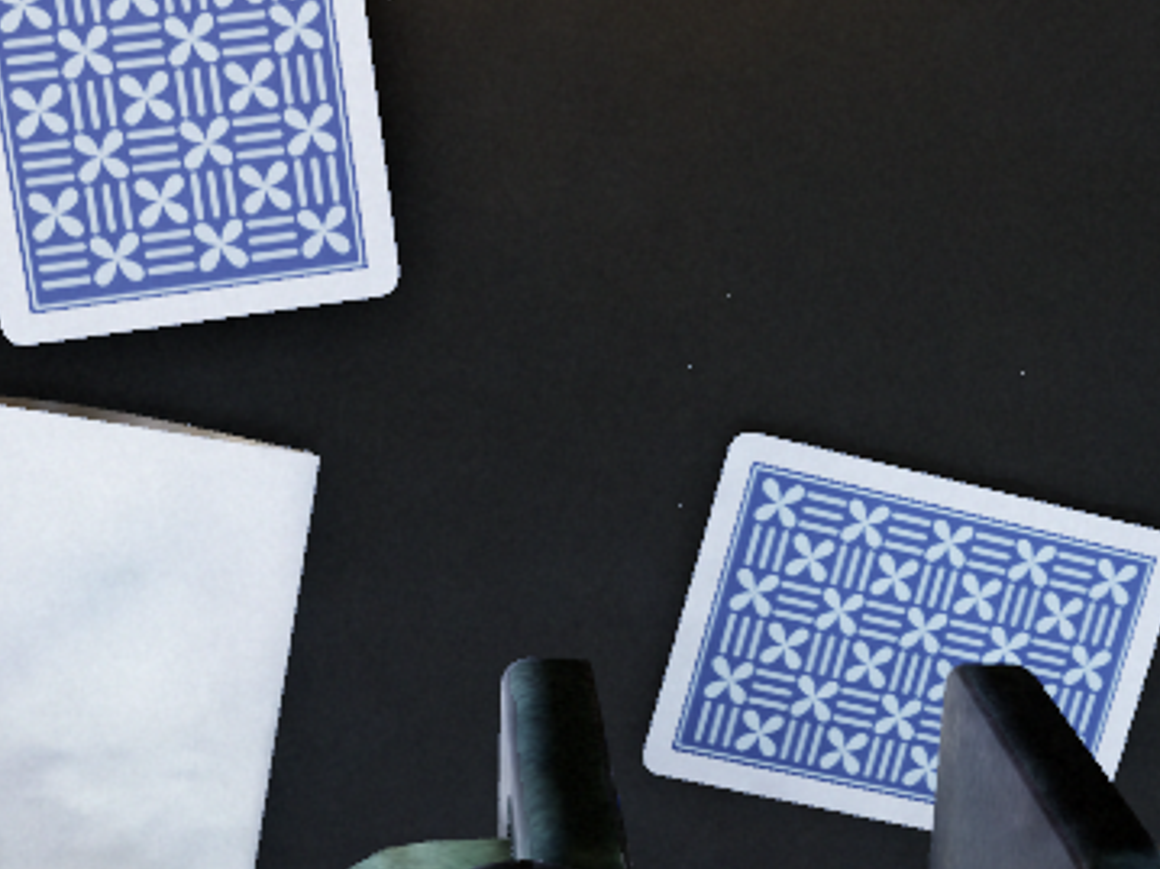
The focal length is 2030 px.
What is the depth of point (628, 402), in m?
0.350
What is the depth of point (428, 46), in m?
0.335
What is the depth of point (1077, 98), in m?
0.354
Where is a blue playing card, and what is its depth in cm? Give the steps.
Position in the image: (799, 686)
Edges: (873, 816), (954, 481)
Apparent size = √((954 − 873)² + (816 − 481)²) = 345 px
True size ≈ 6.3 cm
Distance = focal length × true size ÷ apparent size = 2030 × 6.3 ÷ 345 = 37.1 cm
